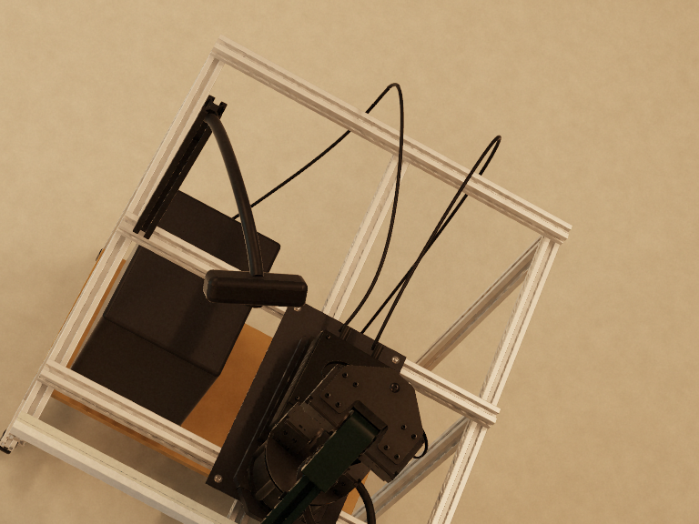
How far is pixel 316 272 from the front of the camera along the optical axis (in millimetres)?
3011

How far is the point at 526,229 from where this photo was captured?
3159mm

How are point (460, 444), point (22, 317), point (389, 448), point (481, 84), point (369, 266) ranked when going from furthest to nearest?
point (481, 84), point (369, 266), point (22, 317), point (460, 444), point (389, 448)

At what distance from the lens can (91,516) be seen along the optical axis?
2.755 metres

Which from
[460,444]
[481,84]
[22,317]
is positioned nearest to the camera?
[460,444]

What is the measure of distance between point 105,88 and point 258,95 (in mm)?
233

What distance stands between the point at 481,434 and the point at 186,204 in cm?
54.1

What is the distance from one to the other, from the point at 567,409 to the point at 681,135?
1.786ft

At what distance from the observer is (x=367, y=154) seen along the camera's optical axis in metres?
3.120

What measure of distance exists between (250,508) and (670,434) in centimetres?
114.9

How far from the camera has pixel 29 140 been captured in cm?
294.5

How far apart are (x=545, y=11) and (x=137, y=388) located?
108.2 cm

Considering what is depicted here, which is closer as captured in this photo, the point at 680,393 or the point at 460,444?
the point at 460,444

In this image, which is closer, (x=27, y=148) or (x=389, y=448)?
(x=389, y=448)

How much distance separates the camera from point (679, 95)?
3.358 metres

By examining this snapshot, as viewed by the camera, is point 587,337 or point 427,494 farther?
point 587,337

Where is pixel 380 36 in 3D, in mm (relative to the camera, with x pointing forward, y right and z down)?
(3213, 49, -350)

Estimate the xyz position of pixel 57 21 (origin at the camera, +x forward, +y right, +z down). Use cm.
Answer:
(303.8, -42.8, -35.3)

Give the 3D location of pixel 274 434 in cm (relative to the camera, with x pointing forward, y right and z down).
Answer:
(205.1, -7.4, 17.1)

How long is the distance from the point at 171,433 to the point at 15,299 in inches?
30.33

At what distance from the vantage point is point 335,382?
1.772 metres

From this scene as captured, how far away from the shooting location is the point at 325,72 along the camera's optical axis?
315.4cm

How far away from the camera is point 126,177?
9.752 feet
